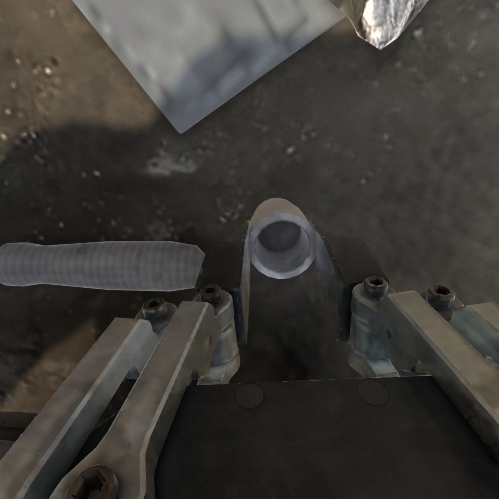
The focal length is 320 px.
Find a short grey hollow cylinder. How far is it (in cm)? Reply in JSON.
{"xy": [268, 241], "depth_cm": 14.4}
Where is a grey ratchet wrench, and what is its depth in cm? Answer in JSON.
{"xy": [100, 257], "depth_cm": 19.3}
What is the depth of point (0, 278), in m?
0.197
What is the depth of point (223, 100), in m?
0.186
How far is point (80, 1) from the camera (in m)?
0.172
